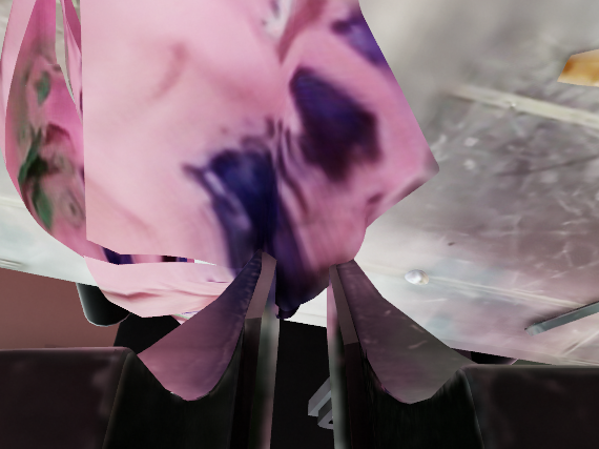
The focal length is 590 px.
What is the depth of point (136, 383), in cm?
3.5
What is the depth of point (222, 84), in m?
0.127
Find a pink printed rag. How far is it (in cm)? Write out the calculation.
Pixel: (178, 129)
Endpoints: (3, 45), (378, 45)
Size in the image = 378 - 3 = 375 px
True size ≈ 8.5 cm
Depth = focal length × true size / size in the image = 590 × 8.5 / 375 = 13.4 cm
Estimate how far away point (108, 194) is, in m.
0.130
